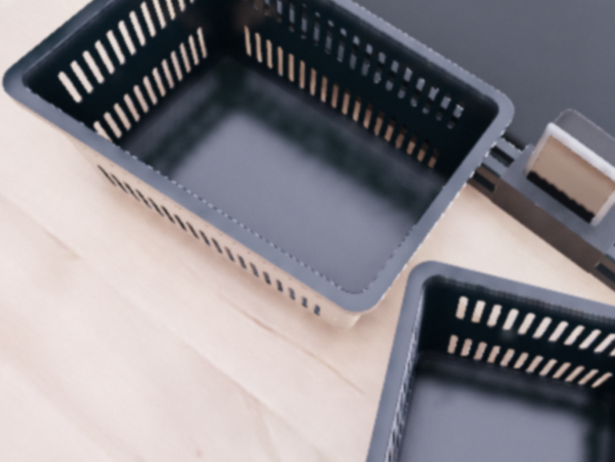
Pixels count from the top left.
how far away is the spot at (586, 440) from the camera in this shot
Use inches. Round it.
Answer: Depth: 10 inches.
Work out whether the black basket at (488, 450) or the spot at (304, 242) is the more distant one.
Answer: Probably the spot at (304, 242).
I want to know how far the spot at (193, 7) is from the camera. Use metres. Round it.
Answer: Looks like 0.34 metres.
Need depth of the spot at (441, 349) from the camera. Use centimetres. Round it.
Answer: Roughly 28 centimetres from the viewpoint.
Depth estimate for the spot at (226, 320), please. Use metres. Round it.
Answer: The spot at (226, 320) sits about 0.30 metres away.
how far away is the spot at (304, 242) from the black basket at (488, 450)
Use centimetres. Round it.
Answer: Straight line: 12 centimetres.
